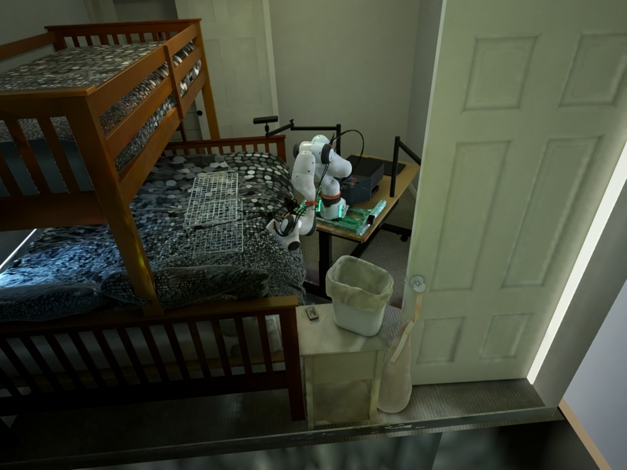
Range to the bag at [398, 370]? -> The bag at [398, 370] appears at a camera distance of 6.5 feet.
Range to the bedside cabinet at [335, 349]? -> The bedside cabinet at [335, 349] appears at a camera distance of 5.6 feet.
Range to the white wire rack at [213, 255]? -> The white wire rack at [213, 255] appears at a camera distance of 6.4 feet.
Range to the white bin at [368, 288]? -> The white bin at [368, 288] appears at a camera distance of 5.9 feet.
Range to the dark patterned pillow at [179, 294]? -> The dark patterned pillow at [179, 294] appears at a camera distance of 5.2 feet.
